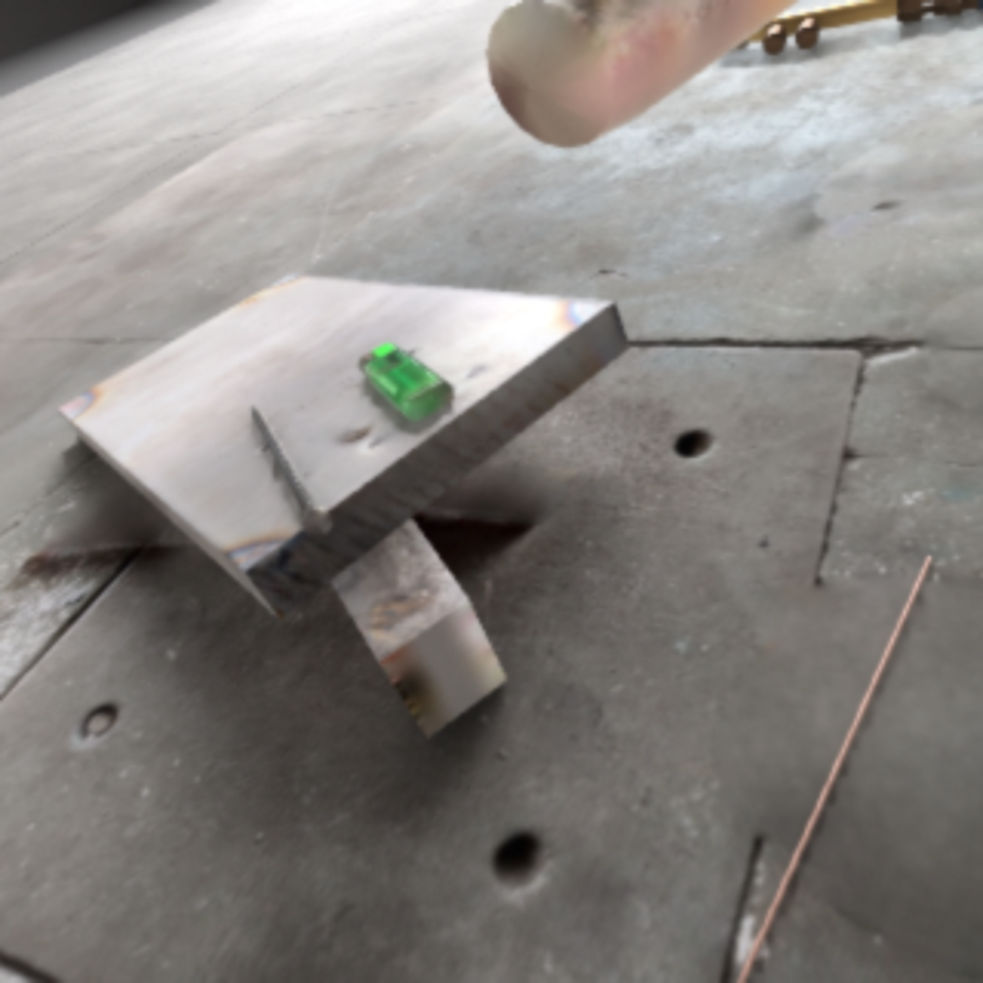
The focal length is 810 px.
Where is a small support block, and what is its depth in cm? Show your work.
Position in the image: (400, 572)
Endpoints: (371, 548), (470, 706)
Size in pixels = √((470 − 371)² + (706 − 548)²) = 186 px
Real size ≈ 7.4 cm
Distance from the camera = focal length × real size / size in pixels = 810 × 7.4 / 186 = 32.2 cm
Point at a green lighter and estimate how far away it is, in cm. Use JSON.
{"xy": [425, 382], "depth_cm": 34.7}
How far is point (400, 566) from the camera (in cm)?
31.7
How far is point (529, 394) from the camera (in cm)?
35.8
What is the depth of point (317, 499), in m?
0.320
